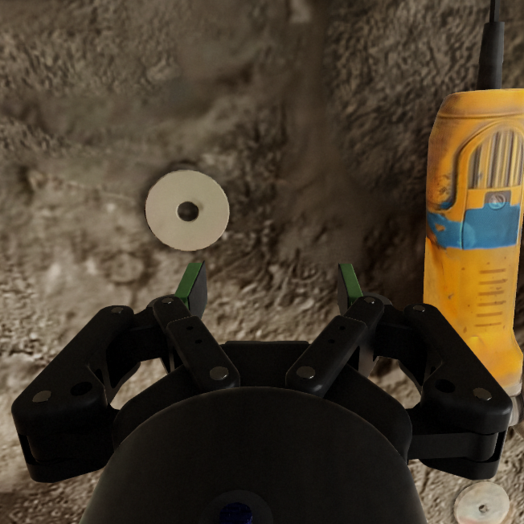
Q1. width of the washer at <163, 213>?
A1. From the image, the width of the washer at <163, 213> is estimated at 61 mm.

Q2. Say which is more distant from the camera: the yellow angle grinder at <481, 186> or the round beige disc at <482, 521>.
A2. Of the yellow angle grinder at <481, 186> and the round beige disc at <482, 521>, the one farther from the camera is the round beige disc.

